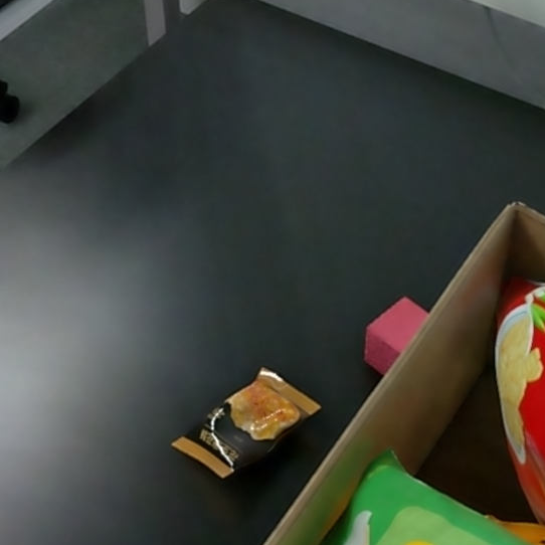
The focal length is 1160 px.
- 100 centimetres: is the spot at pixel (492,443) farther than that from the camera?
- no
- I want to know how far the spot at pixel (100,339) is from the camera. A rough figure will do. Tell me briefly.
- Roughly 76 centimetres.
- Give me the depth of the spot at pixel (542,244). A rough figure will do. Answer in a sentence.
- I'd estimate 64 centimetres.
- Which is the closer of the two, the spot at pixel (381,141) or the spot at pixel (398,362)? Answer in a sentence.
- The spot at pixel (398,362) is nearer the lens.
